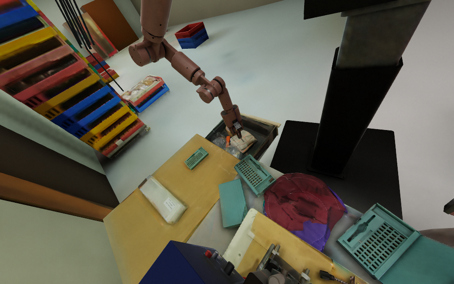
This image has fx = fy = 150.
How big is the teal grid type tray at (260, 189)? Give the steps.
Real span ≈ 12.1 cm
Edge pixels: (242, 159), (267, 189)
Span in pixels = √((267 - 242)² + (189 - 159)²) = 39 px
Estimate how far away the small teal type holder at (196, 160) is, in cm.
75.0
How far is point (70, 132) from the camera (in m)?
1.610
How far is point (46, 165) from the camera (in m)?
1.223
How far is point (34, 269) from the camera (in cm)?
58.7
